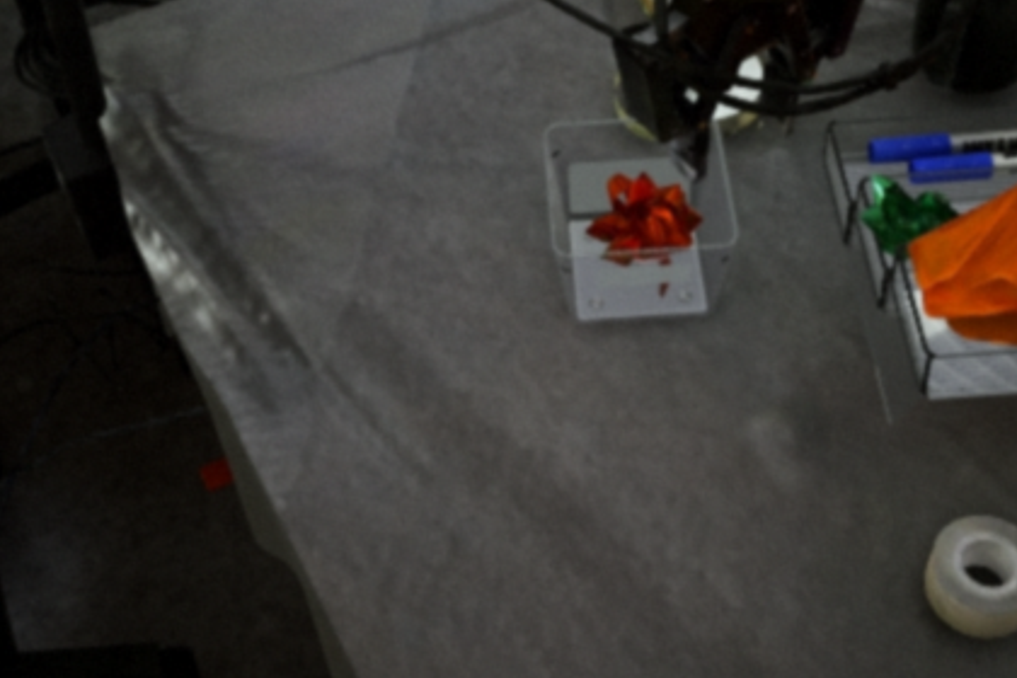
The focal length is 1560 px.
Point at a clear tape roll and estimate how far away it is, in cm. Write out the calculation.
Pixel: (991, 548)
Edges: (965, 634), (1003, 520)
Apparent size = sqrt((1003 - 965)^2 + (634 - 520)^2) = 120 px
Actual size ≈ 5.8 cm
Distance from the camera = focal length * actual size / apparent size = 1560 * 5.8 / 120 = 75.4 cm
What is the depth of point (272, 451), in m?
0.84
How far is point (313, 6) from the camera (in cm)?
107.8
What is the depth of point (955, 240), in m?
0.78
